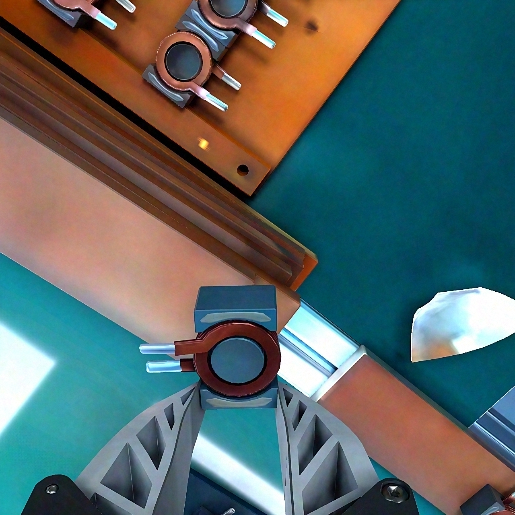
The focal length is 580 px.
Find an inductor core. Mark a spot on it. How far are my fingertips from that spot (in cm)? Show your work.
Where the fingertips would meet: at (240, 378), depth ≈ 18.0 cm
Inductor core: at (188, 49), depth ≈ 25.3 cm
Ahead = object depth - fingertip depth = 25.3 - 18.0 = 7.3 cm
Right of the fingertips ≈ -2.4 cm
Down from the fingertips ≈ -12.8 cm
Straight-line distance = √(ahead² + right² + down²) = √(7.3² + (-2.4)² + (-12.8)²) = 14.9 cm
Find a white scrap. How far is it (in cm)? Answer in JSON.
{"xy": [466, 313], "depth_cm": 29.0}
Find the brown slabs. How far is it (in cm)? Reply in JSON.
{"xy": [243, 228], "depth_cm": 25.0}
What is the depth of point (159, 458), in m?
0.159
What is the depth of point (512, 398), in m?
1.168
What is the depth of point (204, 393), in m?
0.168
